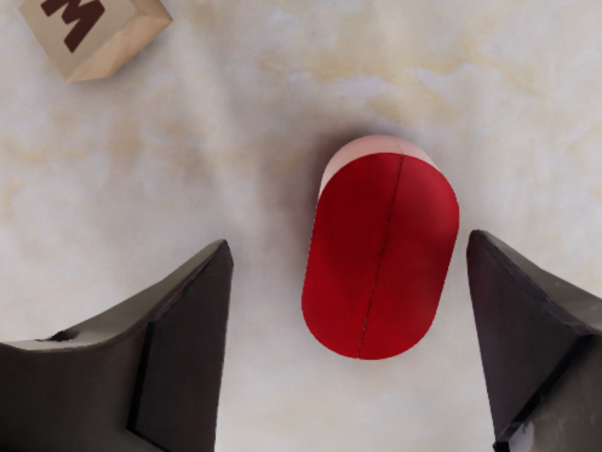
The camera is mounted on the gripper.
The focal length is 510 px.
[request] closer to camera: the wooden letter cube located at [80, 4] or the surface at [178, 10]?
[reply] The wooden letter cube located at [80, 4].
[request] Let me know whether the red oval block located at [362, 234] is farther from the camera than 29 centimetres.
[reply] No.
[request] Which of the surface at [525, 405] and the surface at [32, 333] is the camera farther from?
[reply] The surface at [32, 333].
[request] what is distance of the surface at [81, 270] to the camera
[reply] 18.8 centimetres.
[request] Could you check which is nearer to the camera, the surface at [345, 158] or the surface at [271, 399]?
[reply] The surface at [345, 158].
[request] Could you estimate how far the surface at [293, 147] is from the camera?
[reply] 16.6 centimetres.
